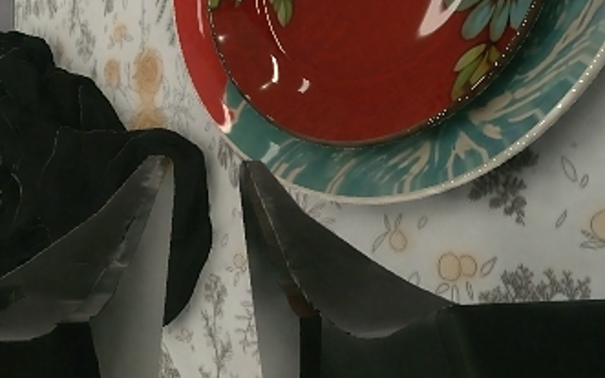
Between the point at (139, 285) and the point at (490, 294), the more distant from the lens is the point at (490, 294).
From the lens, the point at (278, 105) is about 271mm away.
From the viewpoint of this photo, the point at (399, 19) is 243mm away.
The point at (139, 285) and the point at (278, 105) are 185mm apart.
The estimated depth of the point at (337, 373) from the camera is 63mm.
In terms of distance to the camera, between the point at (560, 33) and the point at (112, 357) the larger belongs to the point at (560, 33).
